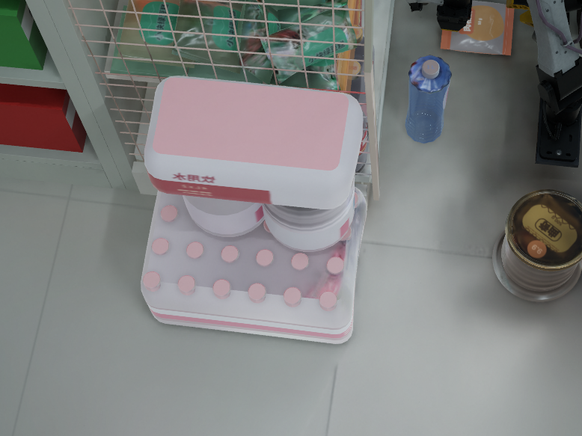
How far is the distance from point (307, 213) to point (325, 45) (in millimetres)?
275

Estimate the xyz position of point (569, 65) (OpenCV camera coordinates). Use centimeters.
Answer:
(50.4, -27.6, 229.6)

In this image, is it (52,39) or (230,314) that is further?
(230,314)

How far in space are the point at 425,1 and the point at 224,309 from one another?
753mm

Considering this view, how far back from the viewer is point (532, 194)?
92.00 inches

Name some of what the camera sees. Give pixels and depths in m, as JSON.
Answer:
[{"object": "blue water bottle", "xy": [421, 108], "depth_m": 2.430}]

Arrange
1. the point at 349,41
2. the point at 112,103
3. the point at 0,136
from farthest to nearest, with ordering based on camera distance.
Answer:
the point at 0,136, the point at 112,103, the point at 349,41

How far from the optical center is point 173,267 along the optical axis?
7.478ft

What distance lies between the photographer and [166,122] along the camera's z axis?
1974 millimetres

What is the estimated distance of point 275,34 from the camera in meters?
2.042

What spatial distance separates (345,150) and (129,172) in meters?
0.664

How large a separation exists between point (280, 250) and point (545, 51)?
598 millimetres

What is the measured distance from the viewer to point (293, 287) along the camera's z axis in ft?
7.383

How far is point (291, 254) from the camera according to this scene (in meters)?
2.277

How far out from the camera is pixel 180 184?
2009mm

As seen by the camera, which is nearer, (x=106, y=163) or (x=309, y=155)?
(x=309, y=155)

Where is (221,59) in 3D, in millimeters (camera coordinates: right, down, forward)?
(-113, -260, 2067)

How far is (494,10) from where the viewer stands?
8.651 feet
